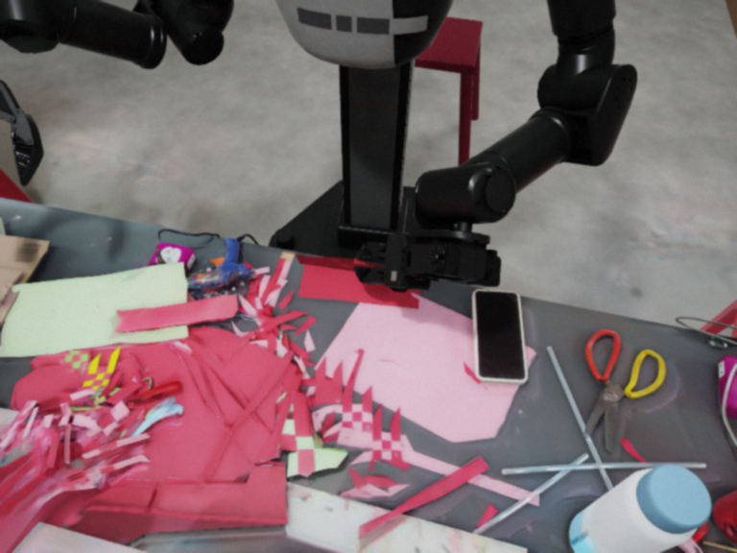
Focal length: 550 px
Check whether the distance from the camera to the green paper sheet @ (134, 286) is below 160 centimetres.
(a) Yes
(b) No
(a) Yes
Check whether the distance from the camera to the stacked red paper @ (83, 516) is below 150 centimetres.
(a) Yes
(b) No
(a) Yes
Check whether the distance from the camera to the paper slivers @ (384, 487) is below 50 centimetres.
(a) No
(b) Yes
(a) No
Check whether the distance from the camera to the red paper strip @ (164, 318) is below 70 centimetres.
(a) No
(b) Yes
(a) No
